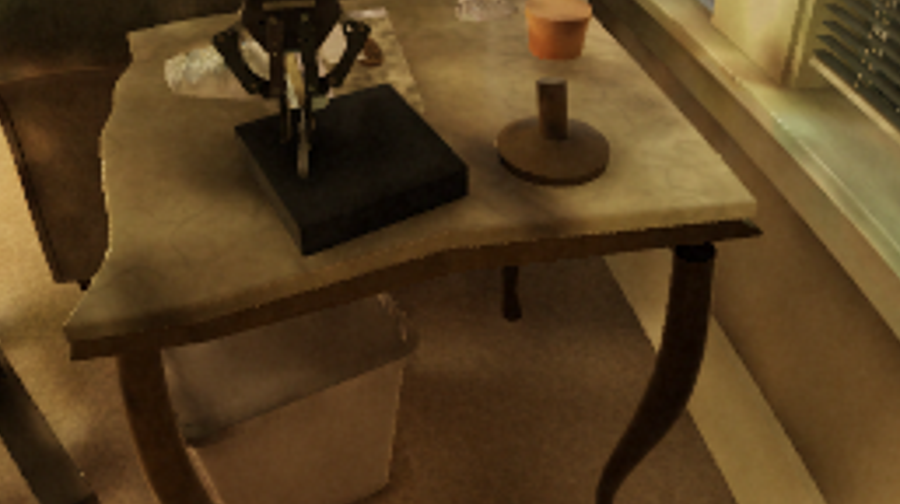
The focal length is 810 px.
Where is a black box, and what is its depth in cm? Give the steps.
Location: (386, 148)
Edges: (263, 194), (433, 130)
Size in the image = sqrt((433 - 263)^2 + (194 - 130)^2) = 182 px
Real size ≈ 15.5 cm
Distance = focal length * real size / size in the image = 810 * 15.5 / 182 = 69.0 cm
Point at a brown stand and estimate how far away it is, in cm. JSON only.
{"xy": [537, 152], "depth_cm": 67.4}
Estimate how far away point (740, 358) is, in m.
1.064
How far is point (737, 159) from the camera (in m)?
1.006
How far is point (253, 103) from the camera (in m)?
0.782
